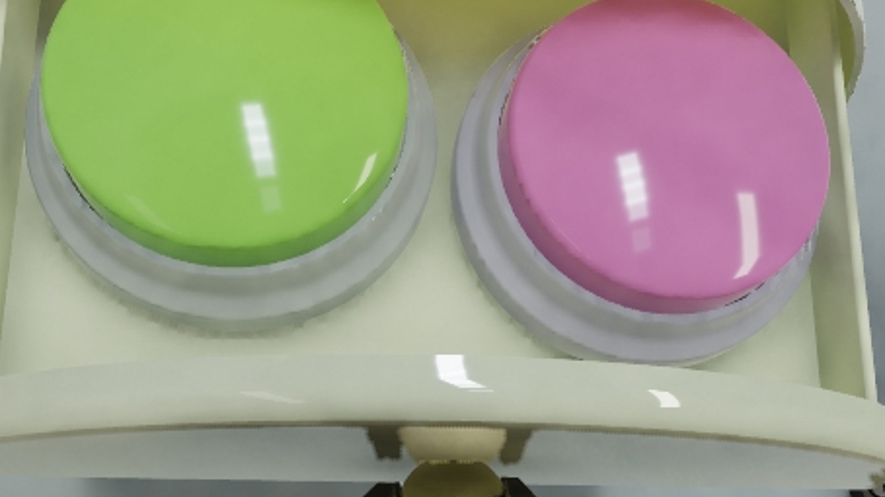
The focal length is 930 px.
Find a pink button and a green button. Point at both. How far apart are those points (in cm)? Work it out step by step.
Pink button: pixel (694, 178), depth ≈ 18.3 cm
Green button: pixel (238, 69), depth ≈ 17.3 cm
Offset across the image ≈ 8.9 cm
Depth offset = 18.3 - 17.3 = 1.0 cm
Straight-line distance = √(offset across the image² + depth offset²) = √(8.9² + 1.0²) = 9.0 cm
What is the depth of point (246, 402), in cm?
13.0
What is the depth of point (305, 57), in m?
0.177
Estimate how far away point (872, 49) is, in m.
0.461
